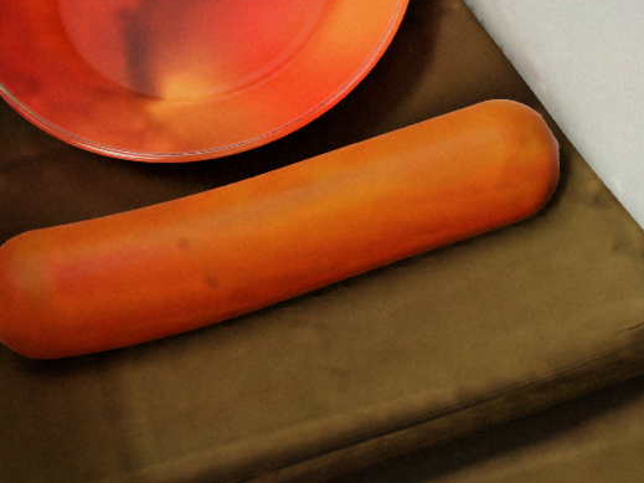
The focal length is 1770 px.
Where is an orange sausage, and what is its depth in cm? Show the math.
Position in the image: (303, 214)
Opposite edges: (260, 175), (294, 296)
Size in the image = sqrt((294 - 260)^2 + (296 - 175)^2) = 126 px
Physical size ≈ 2.5 cm
Distance from the camera = focal length * physical size / size in the image = 1770 * 2.5 / 126 = 35.1 cm
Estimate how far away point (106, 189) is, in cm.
36.4
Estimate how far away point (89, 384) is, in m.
0.344
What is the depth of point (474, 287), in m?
0.345
